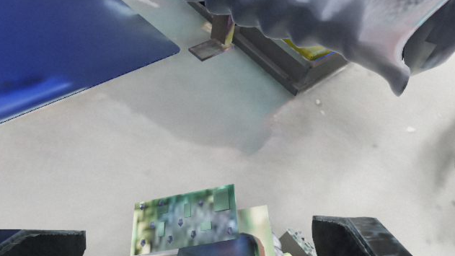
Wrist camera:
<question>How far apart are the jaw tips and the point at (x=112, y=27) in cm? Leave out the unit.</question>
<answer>20.3</answer>
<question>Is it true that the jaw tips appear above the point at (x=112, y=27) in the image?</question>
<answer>no</answer>
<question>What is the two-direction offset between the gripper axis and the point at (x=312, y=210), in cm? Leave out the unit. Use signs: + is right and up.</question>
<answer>[5.0, -1.9]</answer>
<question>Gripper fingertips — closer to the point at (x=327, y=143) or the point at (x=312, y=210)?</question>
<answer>point at (x=312, y=210)</answer>
